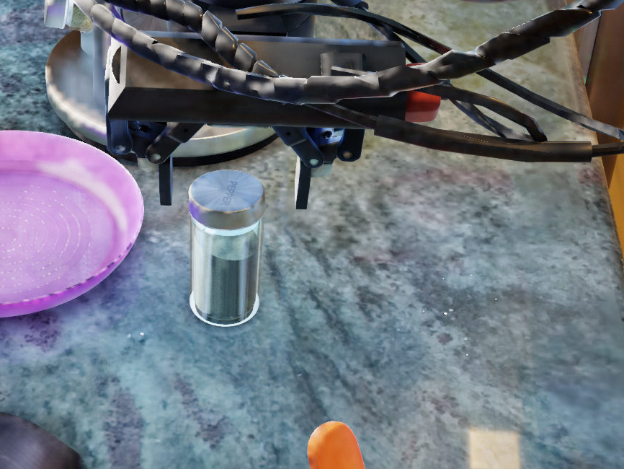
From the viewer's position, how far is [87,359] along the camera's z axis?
0.802 meters

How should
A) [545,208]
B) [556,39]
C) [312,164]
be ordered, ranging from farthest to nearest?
[556,39]
[545,208]
[312,164]

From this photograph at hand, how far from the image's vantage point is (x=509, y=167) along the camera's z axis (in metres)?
0.987

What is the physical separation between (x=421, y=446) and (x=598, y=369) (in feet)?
0.434

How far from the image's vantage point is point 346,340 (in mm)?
830

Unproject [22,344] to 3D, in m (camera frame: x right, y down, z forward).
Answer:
(-0.173, 0.066, 0.809)

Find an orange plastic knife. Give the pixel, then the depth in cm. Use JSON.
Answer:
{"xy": [328, 440], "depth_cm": 56.6}

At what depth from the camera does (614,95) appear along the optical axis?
150.3cm

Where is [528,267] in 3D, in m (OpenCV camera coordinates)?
(0.143, 0.022, 0.897)

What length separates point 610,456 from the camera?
0.767 meters

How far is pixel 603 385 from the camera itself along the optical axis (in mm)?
812

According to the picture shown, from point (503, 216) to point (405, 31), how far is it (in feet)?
1.097

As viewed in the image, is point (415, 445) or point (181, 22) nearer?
point (181, 22)

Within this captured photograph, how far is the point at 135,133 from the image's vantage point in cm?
74.1

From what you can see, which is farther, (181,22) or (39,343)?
(39,343)

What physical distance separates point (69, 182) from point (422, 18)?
0.374 metres

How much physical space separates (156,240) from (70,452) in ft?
0.668

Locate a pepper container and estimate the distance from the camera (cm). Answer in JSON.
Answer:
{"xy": [230, 271], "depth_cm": 79.9}

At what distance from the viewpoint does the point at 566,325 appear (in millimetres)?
853
